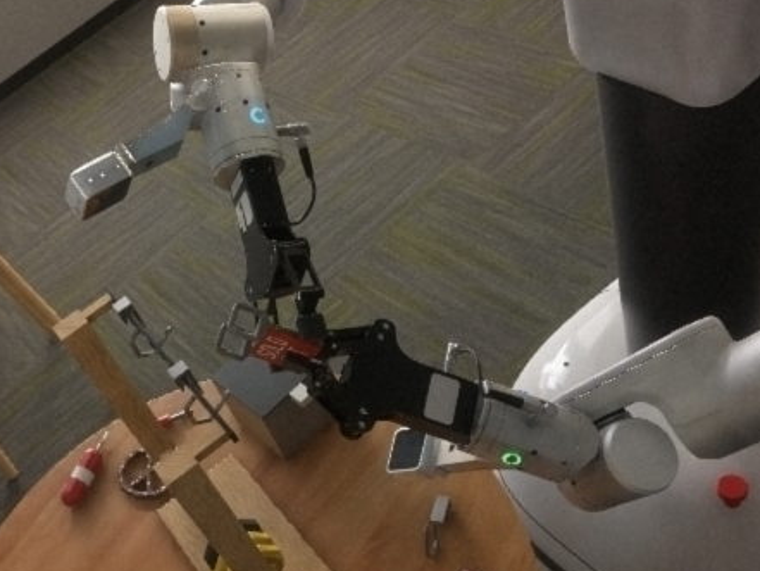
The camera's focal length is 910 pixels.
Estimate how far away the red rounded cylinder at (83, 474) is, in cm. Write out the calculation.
True size: about 9.7 cm
Edges: (65, 506), (108, 431)
Apparent size = sqrt((108 - 65)^2 + (506 - 431)^2) = 86 px
Distance from the camera = focal length * true size / apparent size = 910 * 9.7 / 86 = 102.6 cm
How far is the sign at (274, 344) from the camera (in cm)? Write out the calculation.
True size: about 7.2 cm
Edges: (224, 325), (312, 358)
Apparent size = sqrt((312 - 224)^2 + (358 - 325)^2) = 94 px
Distance from the camera = focal length * true size / apparent size = 910 * 7.2 / 94 = 69.7 cm
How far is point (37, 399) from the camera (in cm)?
231.0
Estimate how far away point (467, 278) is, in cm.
205.7
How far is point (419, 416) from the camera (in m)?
0.665
